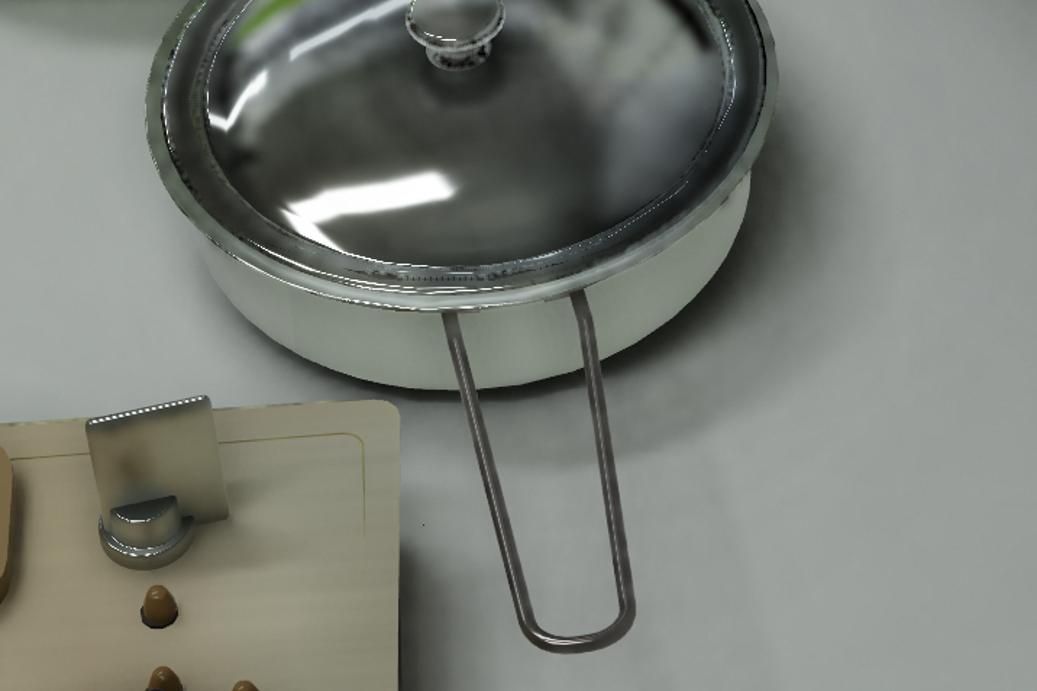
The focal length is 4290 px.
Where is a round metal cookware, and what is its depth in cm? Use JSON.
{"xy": [475, 105], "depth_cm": 66.7}
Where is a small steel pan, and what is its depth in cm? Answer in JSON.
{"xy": [439, 349], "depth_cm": 65.7}
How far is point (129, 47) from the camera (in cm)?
73.7
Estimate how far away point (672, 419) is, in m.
0.66
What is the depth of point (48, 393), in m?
0.68
